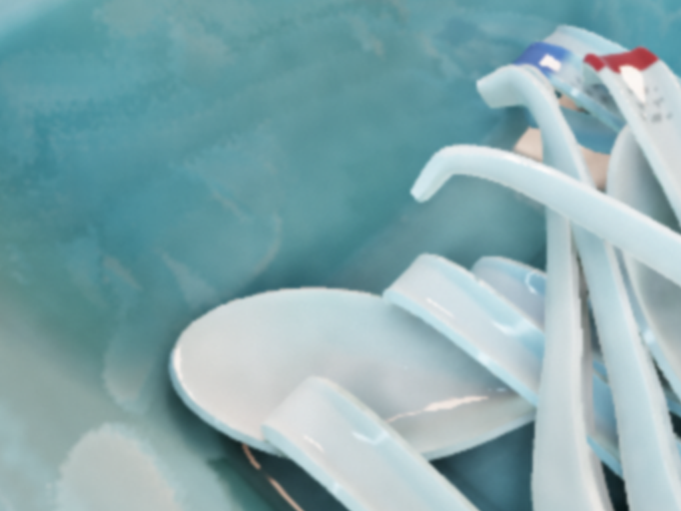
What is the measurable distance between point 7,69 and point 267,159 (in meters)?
0.051

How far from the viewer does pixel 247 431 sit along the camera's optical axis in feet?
0.390

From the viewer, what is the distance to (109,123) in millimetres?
102

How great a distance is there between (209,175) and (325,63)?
0.032m

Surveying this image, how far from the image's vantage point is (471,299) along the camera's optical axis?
0.129m

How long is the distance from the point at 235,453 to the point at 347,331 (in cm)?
3.4

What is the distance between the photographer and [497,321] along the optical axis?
127 mm

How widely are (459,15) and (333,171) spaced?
0.048 meters

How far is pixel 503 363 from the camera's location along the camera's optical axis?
0.400ft

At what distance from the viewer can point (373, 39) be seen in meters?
0.134

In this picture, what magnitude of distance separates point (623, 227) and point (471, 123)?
0.274 ft

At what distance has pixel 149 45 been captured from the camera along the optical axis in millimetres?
100

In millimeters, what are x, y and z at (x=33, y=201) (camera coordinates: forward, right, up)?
(97, -44, 8)

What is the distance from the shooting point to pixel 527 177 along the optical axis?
9.8 centimetres

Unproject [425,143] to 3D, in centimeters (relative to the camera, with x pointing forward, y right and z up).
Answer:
(16.3, 2.1, 2.8)

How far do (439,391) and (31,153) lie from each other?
9.2cm

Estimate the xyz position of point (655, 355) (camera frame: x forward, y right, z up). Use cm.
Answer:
(11.4, 5.5, -1.7)

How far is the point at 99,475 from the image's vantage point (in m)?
0.071
